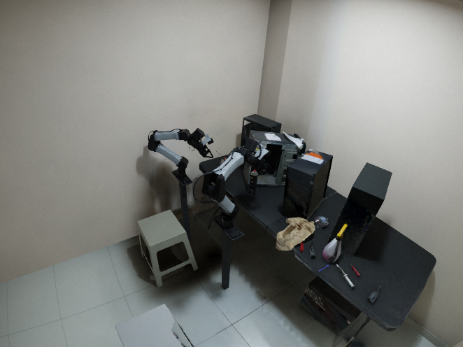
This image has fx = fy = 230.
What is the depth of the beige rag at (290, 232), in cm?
133.9
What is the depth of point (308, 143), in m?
1.854
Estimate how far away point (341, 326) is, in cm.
134.9
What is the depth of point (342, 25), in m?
1.249
